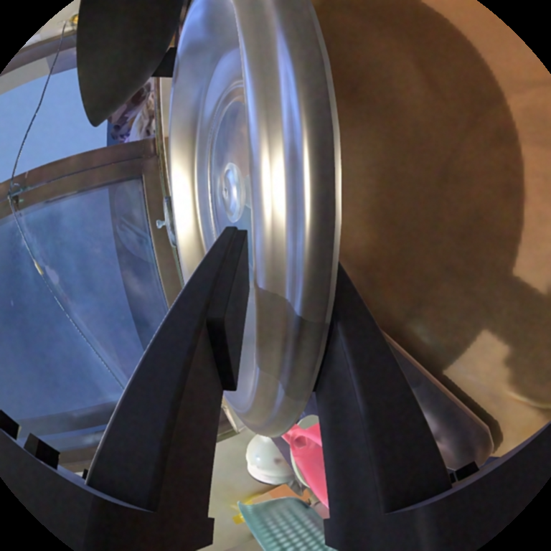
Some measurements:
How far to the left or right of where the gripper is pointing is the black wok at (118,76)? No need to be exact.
left by 17 cm

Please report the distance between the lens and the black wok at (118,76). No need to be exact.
15 cm

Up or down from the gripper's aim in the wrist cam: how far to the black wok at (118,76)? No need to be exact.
up by 15 cm

